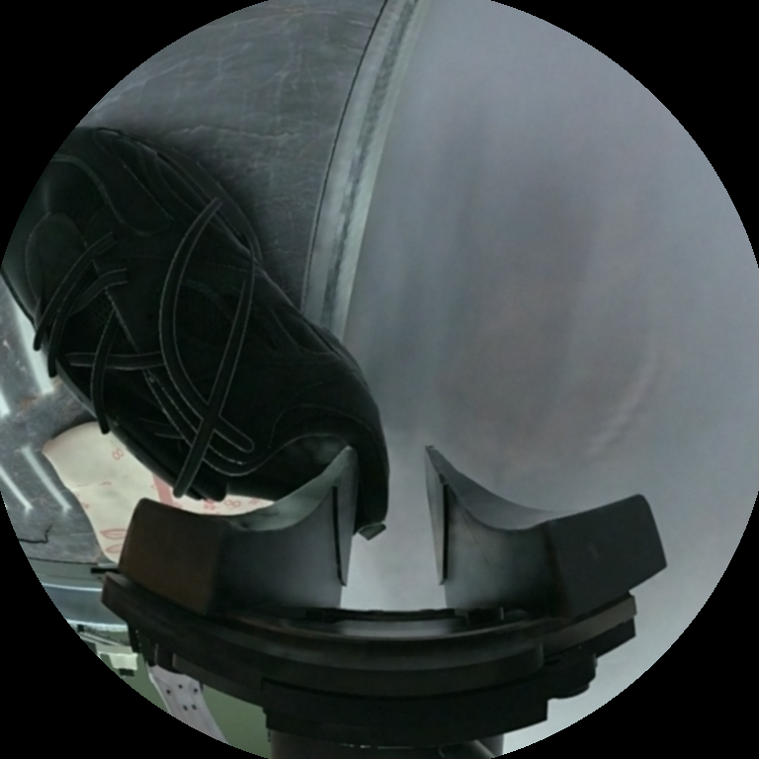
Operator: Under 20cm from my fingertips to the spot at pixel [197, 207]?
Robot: yes
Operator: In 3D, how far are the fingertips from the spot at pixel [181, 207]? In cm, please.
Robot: about 14.0cm
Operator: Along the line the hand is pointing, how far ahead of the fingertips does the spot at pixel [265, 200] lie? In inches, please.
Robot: about 3.1in
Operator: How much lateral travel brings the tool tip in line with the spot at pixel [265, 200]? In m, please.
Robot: left by 0.072m
